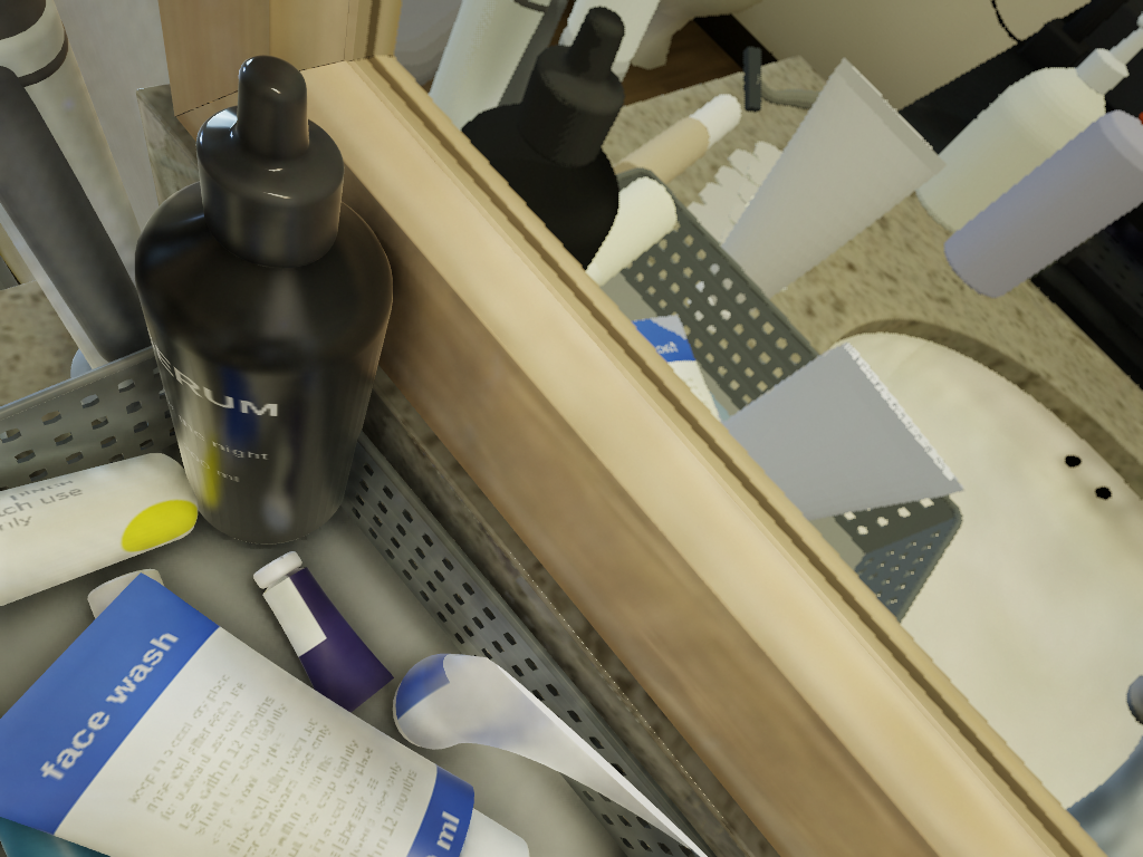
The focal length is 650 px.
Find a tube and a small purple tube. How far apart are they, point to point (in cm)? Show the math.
Tube: pixel (496, 718), depth ≈ 13.9 cm
Small purple tube: pixel (319, 644), depth ≈ 21.5 cm
Offset across the image ≈ 6.8 cm
Depth offset = 21.5 - 13.9 = 7.6 cm
Total distance = √(offset across the image² + depth offset²) = √(6.8² + 7.6²) = 10.2 cm
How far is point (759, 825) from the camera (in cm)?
17.1
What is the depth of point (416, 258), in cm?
15.0
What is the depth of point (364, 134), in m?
0.152
